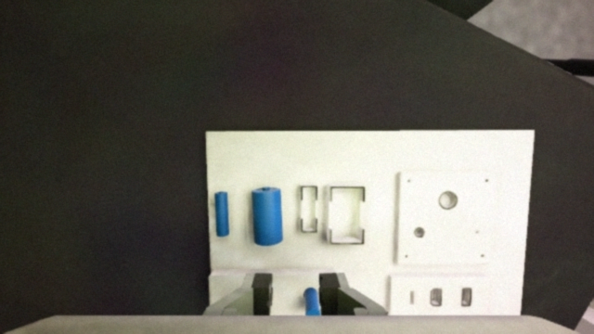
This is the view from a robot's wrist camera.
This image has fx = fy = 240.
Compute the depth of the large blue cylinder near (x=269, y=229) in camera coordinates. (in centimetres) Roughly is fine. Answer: 25 cm.
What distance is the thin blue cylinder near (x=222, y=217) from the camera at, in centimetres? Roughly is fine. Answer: 27 cm.
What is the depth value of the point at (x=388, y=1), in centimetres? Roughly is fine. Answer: 27 cm.
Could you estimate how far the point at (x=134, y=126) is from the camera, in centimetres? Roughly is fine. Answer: 28 cm.
